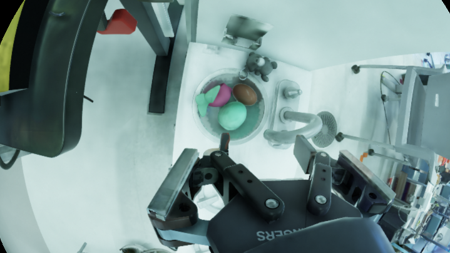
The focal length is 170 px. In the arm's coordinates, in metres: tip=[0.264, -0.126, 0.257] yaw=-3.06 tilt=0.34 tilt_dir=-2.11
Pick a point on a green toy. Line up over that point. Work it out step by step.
Green toy: at (231, 116)
Going straight down, the gripper lands at: (225, 122)
Error right in the picture ≈ 0.009 m
Error up in the picture ≈ 0.013 m
Picture right, in the arm's axes = (cos(yaw), sin(yaw)) = (cos(-3.06), sin(-3.06)) = (-0.997, -0.082)
Picture up, in the arm's axes = (-sin(yaw), cos(yaw)) = (0.082, -0.997)
Move = error right × picture right + error up × picture up = 0.009 × (-0.997, -0.082) + 0.013 × (0.082, -0.997) = (-0.008, -0.014) m
Goal = tip + move = (0.264, -0.126) + (-0.008, -0.014) = (0.256, -0.140) m
Length of the move = √((-0.008)² + (-0.014)²) = 0.016 m
Lined up before moving (within 0.02 m)? 0.016 < 0.02, so yes
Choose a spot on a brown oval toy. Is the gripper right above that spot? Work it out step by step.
Brown oval toy: at (245, 95)
Going straight down, the gripper lands at: (225, 122)
Error right in the picture ≈ 0.040 m
Error up in the picture ≈ 0.060 m
Picture right, in the arm's axes = (cos(yaw), sin(yaw)) = (cos(-3.06), sin(-3.06)) = (-0.997, -0.082)
Picture up, in the arm's axes = (-sin(yaw), cos(yaw)) = (0.082, -0.997)
Move = error right × picture right + error up × picture up = 0.040 × (-0.997, -0.082) + 0.060 × (0.082, -0.997) = (-0.035, -0.063) m
Goal = tip + move = (0.264, -0.126) + (-0.035, -0.063) = (0.229, -0.189) m
Length of the move = √((-0.035)² + (-0.063)²) = 0.072 m
Lined up (within 0.02 m)? 0.072 ≥ 0.02, so no
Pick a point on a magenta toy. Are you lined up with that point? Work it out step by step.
Magenta toy: at (211, 98)
Going straight down, the gripper lands at: (225, 122)
Error right in the picture ≈ -0.032 m
Error up in the picture ≈ 0.051 m
Picture right, in the arm's axes = (cos(yaw), sin(yaw)) = (cos(-3.06), sin(-3.06)) = (-0.997, -0.082)
Picture up, in the arm's axes = (-sin(yaw), cos(yaw)) = (0.082, -0.997)
Move = error right × picture right + error up × picture up = -0.032 × (-0.997, -0.082) + 0.051 × (0.082, -0.997) = (0.036, -0.048) m
Goal = tip + move = (0.264, -0.126) + (0.036, -0.048) = (0.300, -0.174) m
Length of the move = √(0.036² + (-0.048)²) = 0.060 m
Lined up (within 0.02 m)? 0.060 ≥ 0.02, so no
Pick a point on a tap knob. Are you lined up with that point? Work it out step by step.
Tap knob: at (291, 93)
Going straight down, the gripper lands at: (225, 122)
Error right in the picture ≈ 0.118 m
Error up in the picture ≈ 0.066 m
Picture right, in the arm's axes = (cos(yaw), sin(yaw)) = (cos(-3.06), sin(-3.06)) = (-0.997, -0.082)
Picture up, in the arm's axes = (-sin(yaw), cos(yaw)) = (0.082, -0.997)
Move = error right × picture right + error up × picture up = 0.118 × (-0.997, -0.082) + 0.066 × (0.082, -0.997) = (-0.112, -0.075) m
Goal = tip + move = (0.264, -0.126) + (-0.112, -0.075) = (0.152, -0.201) m
Length of the move = √((-0.112)² + (-0.075)²) = 0.135 m
Lined up (within 0.02 m)? 0.135 ≥ 0.02, so no
